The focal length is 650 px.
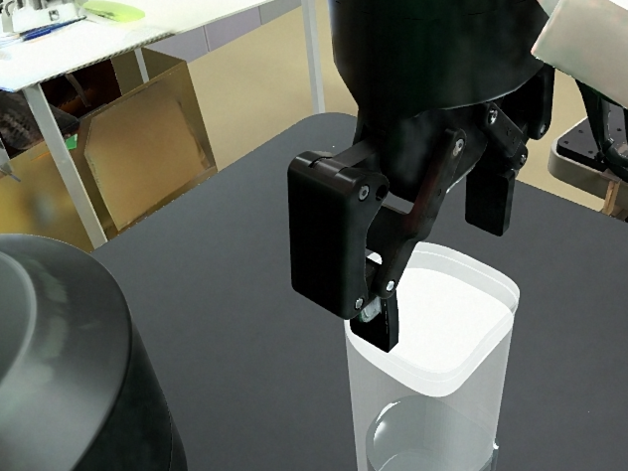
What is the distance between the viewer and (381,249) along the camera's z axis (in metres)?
0.25

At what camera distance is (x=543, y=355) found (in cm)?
55.4

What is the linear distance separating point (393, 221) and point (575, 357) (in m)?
0.37

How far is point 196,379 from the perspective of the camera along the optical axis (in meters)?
0.57

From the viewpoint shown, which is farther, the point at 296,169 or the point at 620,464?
the point at 620,464

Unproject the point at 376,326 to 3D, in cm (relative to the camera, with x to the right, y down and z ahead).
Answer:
(2.6, 3.8, 27.8)

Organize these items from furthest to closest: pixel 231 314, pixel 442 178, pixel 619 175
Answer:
pixel 231 314, pixel 619 175, pixel 442 178

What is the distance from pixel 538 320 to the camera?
0.58 m

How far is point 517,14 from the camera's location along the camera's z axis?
19.4 cm

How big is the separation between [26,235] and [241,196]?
0.50 m

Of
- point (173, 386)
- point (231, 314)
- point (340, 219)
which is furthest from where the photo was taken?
point (231, 314)

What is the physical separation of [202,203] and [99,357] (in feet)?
1.83

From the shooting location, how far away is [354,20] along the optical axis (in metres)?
0.21

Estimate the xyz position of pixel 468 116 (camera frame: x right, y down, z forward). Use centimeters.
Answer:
(5.9, -4.5, 25.2)

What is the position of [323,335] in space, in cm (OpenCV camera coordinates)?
(0.8, 9.0, 59.1)

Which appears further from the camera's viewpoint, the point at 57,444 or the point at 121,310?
the point at 121,310

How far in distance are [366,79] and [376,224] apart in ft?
0.19

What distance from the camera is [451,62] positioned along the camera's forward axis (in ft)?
0.66

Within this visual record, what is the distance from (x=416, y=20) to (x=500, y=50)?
0.094 feet

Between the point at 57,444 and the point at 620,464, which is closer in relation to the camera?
the point at 57,444

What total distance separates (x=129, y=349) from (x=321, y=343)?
1.249 ft

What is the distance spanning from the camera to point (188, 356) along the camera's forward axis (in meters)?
0.59

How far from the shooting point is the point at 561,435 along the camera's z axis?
19.60 inches
